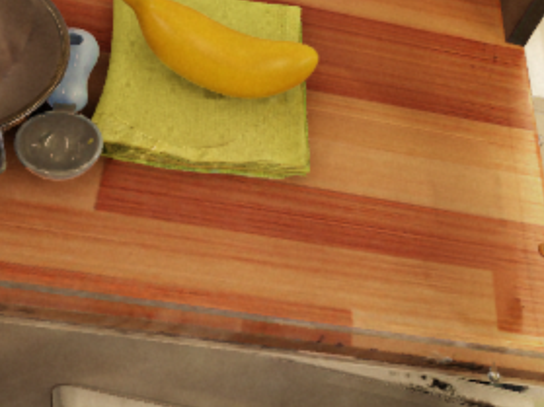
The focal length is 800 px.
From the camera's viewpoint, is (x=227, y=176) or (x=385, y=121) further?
(x=385, y=121)

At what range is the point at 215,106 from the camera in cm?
38.0

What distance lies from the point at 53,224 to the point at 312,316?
11.5 cm

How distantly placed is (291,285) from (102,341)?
0.087 meters

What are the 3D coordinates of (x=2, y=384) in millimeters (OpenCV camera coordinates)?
(-140, 95, 428)

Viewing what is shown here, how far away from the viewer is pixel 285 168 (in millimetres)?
370

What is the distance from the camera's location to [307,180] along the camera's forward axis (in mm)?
377

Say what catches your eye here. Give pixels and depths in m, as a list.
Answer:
- silver metal vessel [8, 39]: 0.375 m
- scoop [61, 147]: 0.354 m
- yellow banana [283, 69]: 0.365 m

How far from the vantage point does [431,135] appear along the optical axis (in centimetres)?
40.7

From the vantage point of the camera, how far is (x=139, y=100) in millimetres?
372

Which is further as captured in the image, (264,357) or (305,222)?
(305,222)

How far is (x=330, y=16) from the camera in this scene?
43.6 cm

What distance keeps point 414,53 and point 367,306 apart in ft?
0.517

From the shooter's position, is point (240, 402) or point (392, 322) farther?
point (240, 402)

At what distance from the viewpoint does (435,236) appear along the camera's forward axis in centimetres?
37.6

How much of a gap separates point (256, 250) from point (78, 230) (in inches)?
2.98

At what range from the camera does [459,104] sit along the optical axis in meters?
0.422

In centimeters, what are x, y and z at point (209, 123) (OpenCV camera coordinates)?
(-2.9, -3.7, 37.4)
